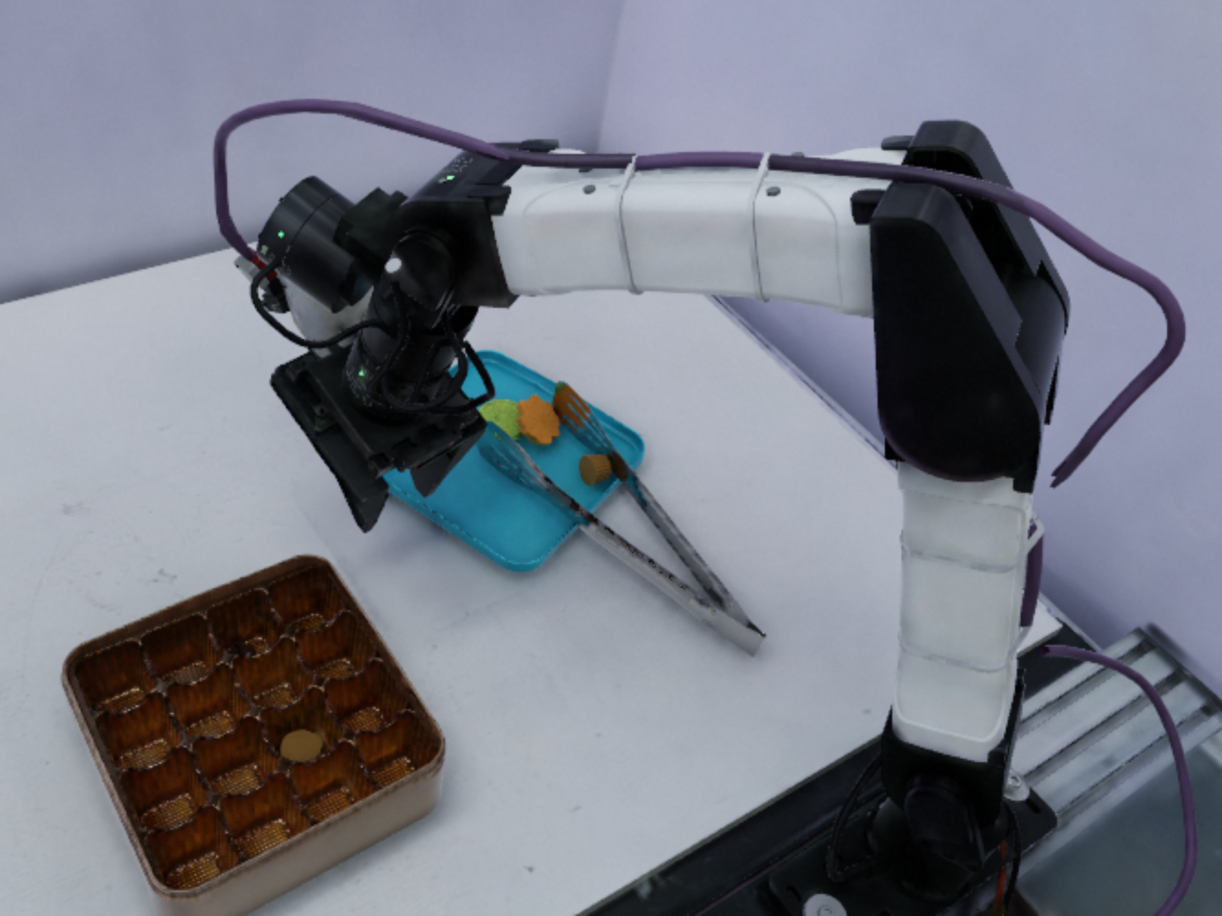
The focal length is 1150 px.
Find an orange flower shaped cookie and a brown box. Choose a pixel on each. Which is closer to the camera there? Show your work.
Orange flower shaped cookie: pixel (545, 418), depth ≈ 96.3 cm
Brown box: pixel (365, 823), depth ≈ 67.8 cm
Comparison: 67.8 < 96.3
Answer: brown box
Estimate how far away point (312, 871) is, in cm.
67.9
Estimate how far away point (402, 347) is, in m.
0.574
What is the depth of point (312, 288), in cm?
62.6
